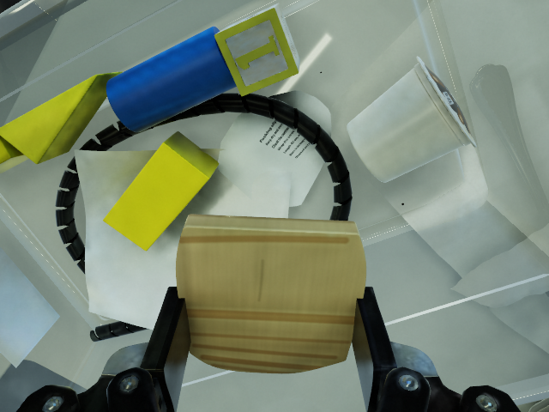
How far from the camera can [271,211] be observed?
25.1 cm

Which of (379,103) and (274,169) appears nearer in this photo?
(379,103)

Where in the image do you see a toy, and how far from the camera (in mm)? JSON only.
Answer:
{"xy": [245, 45], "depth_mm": 183}

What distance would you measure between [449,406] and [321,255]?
0.054 meters

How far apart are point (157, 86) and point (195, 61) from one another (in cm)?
2.2

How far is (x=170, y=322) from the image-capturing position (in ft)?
0.439

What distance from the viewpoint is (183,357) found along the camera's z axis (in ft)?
0.461

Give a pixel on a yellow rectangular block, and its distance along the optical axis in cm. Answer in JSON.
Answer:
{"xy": [137, 218], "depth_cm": 22.9}

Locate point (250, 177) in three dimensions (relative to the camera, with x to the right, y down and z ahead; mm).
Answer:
(-14, -17, 243)

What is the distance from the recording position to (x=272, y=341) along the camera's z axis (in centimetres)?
15.4

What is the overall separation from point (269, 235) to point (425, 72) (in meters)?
0.105

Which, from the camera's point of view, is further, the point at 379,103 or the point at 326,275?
the point at 379,103

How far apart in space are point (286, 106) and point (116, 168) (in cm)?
10.4

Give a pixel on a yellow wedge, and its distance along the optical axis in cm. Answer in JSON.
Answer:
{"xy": [49, 130], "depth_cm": 20.7}

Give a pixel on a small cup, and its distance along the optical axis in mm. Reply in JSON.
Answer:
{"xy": [403, 111], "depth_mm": 185}

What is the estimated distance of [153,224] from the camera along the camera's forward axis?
23.0 cm

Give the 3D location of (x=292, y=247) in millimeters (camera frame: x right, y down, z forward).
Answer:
(6, 13, 133)

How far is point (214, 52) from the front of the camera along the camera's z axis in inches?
7.30

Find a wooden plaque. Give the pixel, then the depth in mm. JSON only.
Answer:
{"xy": [225, 279], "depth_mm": 139}

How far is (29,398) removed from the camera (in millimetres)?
107

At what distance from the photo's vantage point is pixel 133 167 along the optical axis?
0.239m

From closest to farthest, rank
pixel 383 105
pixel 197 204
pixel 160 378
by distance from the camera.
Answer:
pixel 160 378, pixel 383 105, pixel 197 204
